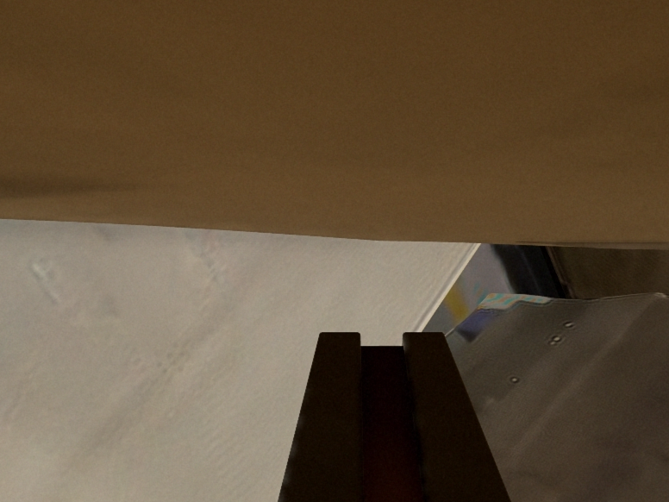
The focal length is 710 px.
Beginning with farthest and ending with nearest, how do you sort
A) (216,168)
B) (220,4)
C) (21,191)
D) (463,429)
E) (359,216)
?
(359,216) > (21,191) > (216,168) > (463,429) > (220,4)

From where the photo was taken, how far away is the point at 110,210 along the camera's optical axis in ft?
0.492

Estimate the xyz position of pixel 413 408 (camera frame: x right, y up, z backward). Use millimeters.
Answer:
(7, -14, -64)

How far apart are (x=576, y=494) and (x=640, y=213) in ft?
2.919

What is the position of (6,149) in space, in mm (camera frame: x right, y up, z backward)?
(-35, 11, -76)

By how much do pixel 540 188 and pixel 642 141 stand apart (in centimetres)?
3.0

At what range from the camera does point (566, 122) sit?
0.056 meters

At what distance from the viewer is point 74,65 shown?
4.6 centimetres

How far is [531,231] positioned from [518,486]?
86.8cm

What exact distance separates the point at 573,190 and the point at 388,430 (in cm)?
4.7

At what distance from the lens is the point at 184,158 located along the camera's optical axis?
0.078m

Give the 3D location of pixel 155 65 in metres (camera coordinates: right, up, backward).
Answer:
(-0.011, 0.012, -0.045)

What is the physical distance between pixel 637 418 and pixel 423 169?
1051 millimetres

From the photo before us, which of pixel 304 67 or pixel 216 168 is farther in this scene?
pixel 216 168

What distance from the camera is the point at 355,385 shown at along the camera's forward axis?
0.219ft

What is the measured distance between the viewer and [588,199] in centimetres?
10.1

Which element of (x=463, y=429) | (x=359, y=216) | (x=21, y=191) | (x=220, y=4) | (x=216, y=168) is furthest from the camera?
(x=359, y=216)

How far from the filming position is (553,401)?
1.106 m

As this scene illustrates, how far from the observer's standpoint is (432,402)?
0.211ft

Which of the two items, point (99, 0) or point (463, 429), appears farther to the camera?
point (463, 429)

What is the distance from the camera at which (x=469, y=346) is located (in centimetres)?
138.1

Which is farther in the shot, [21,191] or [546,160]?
[21,191]
